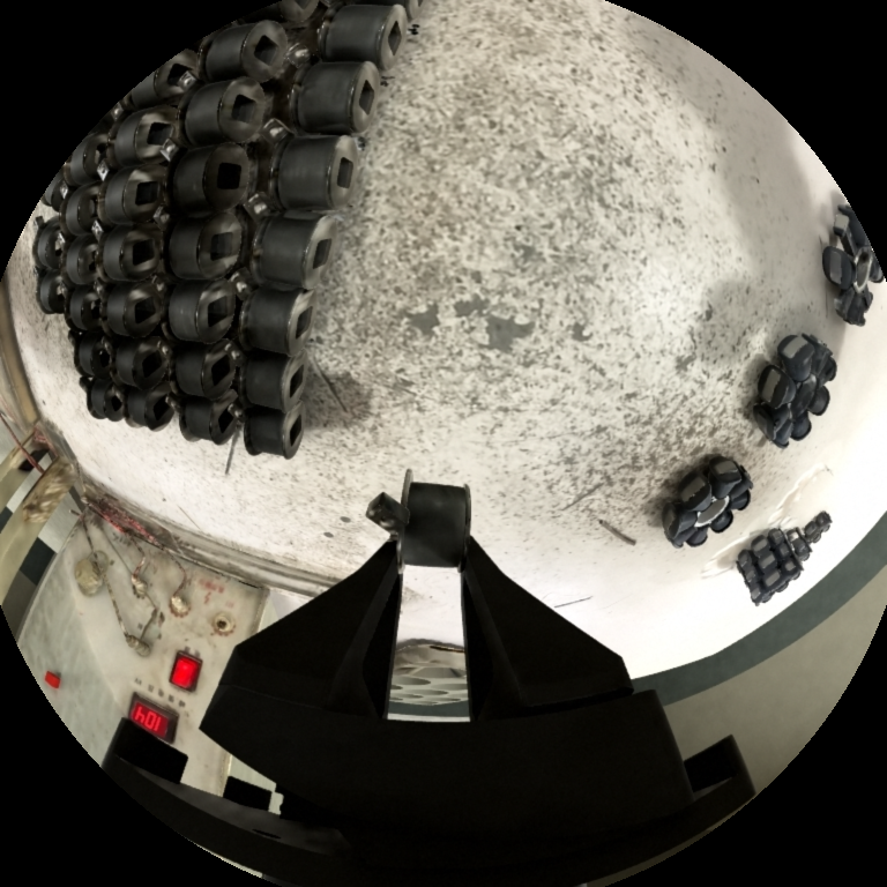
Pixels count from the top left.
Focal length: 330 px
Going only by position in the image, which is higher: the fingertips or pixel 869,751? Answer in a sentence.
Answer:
The fingertips are higher in the image.
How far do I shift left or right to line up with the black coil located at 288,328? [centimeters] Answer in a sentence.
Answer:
Taken left-right from the claw, the black coil located at 288,328 is located 5.2 cm left.
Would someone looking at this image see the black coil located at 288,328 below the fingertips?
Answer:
No.
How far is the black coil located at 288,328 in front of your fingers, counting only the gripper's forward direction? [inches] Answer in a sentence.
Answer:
The axial distance from the jaws to the black coil located at 288,328 is 0.9 in.
